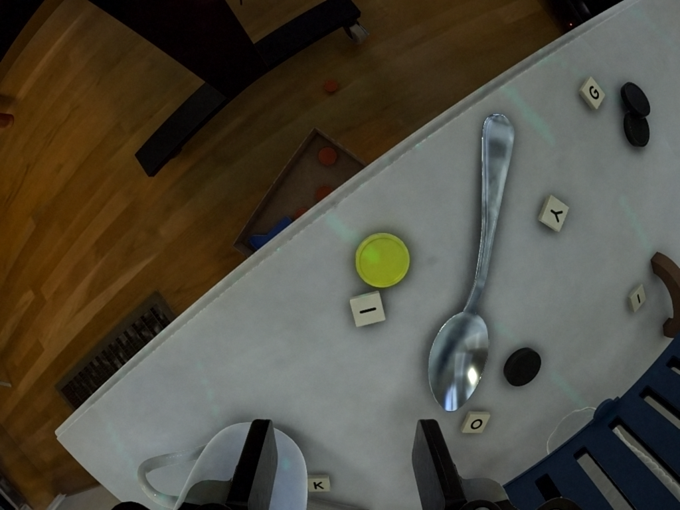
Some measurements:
In this image, the depth of point (x=572, y=405) is roughly 23.0 cm.
The actual distance between point (x=44, y=169) and the metal utensil at (x=453, y=354) is close to 126.4 cm.
The straight-line distance between the yellow token at (x=373, y=258) and point (x=250, y=42) is 50.3 cm.
Going straight from point (x=78, y=228) to point (x=491, y=165) covers 111.7 cm.
